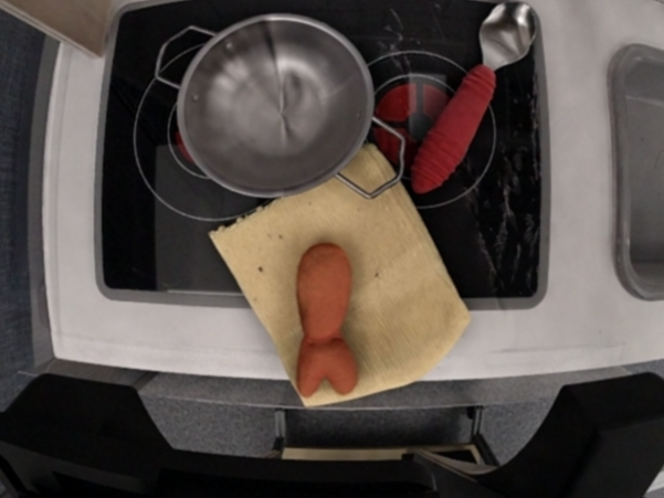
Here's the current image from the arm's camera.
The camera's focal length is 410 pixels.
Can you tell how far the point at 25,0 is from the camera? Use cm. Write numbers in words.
fourteen centimetres
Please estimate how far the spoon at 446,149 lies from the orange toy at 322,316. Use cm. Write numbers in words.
eleven centimetres
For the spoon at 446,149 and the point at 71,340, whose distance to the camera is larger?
the point at 71,340
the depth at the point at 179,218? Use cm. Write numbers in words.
twenty-three centimetres
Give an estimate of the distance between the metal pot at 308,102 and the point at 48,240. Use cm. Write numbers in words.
twenty centimetres
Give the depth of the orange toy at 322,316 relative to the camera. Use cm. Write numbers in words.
nineteen centimetres
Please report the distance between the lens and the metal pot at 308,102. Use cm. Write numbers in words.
twenty-two centimetres
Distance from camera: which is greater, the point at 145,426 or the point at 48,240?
the point at 48,240
